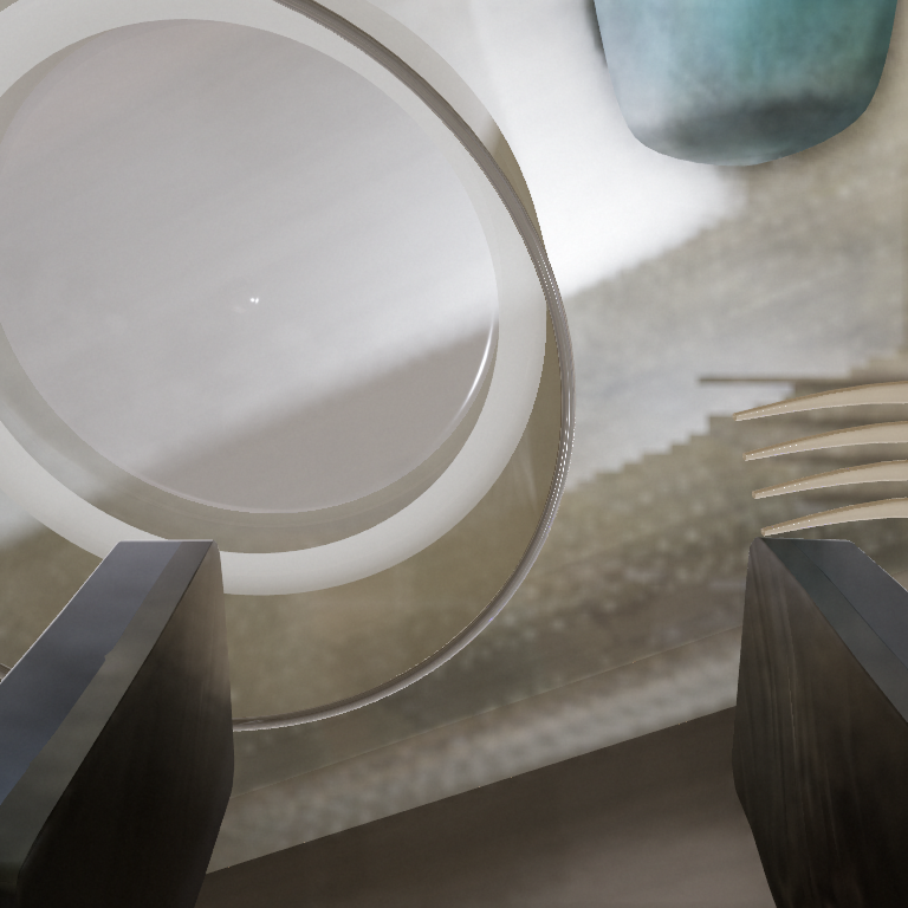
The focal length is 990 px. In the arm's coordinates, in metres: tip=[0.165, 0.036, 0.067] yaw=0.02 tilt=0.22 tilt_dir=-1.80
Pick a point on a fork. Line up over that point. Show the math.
Fork: pixel (810, 401)
Where the gripper would land: (498, 305)
Error right in the picture ≈ 0.050 m
Error up in the picture ≈ -0.019 m
Picture right, in the arm's axes = (cos(yaw), sin(yaw)) = (cos(0.02), sin(0.02)) = (1.000, 0.020)
Picture up, in the arm's axes = (-sin(yaw), cos(yaw)) = (-0.020, 1.000)
Move = error right × picture right + error up × picture up = 0.050 × (1.000, 0.020) + (-0.019) × (-0.020, 1.000) = (0.050, -0.018) m
Goal = tip + move = (0.165, 0.036) + (0.050, -0.018) = (0.215, 0.018) m
Distance to move = √(0.050² + (-0.018)²) = 0.053 m
Lined up to begin with (within 0.02 m)? 0.053 ≥ 0.02, so no
